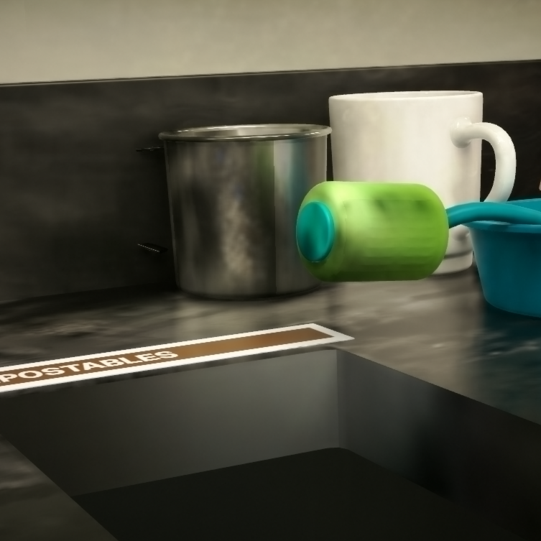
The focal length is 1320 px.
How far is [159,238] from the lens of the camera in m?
0.68

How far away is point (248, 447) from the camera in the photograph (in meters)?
0.51

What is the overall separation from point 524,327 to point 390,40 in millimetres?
249

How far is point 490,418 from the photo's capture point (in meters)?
0.43

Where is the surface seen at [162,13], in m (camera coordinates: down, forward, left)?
(-0.132, 0.678, 0.056)

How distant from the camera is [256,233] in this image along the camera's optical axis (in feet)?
2.02

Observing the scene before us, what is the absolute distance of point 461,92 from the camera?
0.70 metres

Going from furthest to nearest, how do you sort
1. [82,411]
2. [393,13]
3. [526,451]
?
[393,13] → [82,411] → [526,451]

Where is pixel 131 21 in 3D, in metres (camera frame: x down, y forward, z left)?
(-0.126, 0.671, 0.070)

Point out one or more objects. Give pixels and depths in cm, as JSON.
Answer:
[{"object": "green scrub brush", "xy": [404, 223], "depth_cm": 50.4}, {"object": "steel cup", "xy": [226, 184], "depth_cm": 61.0}]

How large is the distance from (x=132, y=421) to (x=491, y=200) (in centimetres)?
23.9

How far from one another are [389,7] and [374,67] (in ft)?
0.14

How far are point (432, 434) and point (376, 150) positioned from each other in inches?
8.70

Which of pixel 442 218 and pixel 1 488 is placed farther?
pixel 442 218

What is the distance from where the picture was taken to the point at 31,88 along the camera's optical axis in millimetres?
635

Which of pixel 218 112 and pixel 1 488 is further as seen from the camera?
pixel 218 112

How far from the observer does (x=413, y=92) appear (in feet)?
2.36

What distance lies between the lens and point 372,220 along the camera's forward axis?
1.628 ft
